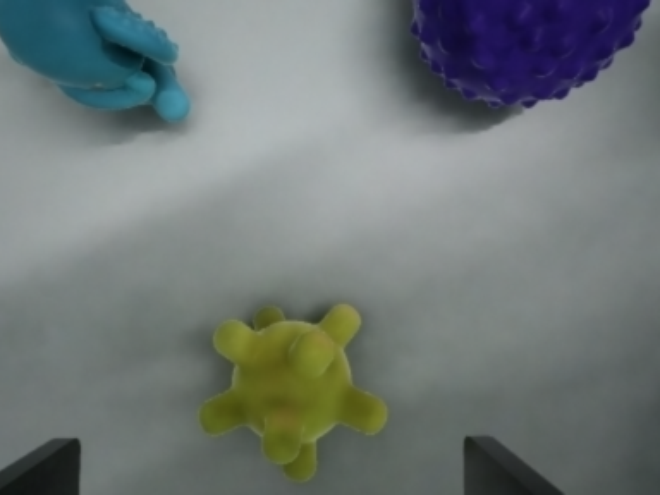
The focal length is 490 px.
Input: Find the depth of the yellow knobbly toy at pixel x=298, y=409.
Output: The camera is 18.2 centimeters from the yellow knobbly toy at pixel x=298, y=409.
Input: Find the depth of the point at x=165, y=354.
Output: The camera is 23.5 centimeters from the point at x=165, y=354.
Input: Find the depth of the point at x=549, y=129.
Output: The camera is 23.9 centimeters from the point at x=549, y=129.
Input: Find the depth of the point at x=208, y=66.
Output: The camera is 22.7 centimeters from the point at x=208, y=66.
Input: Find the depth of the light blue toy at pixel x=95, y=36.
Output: The camera is 14.6 centimeters from the light blue toy at pixel x=95, y=36.
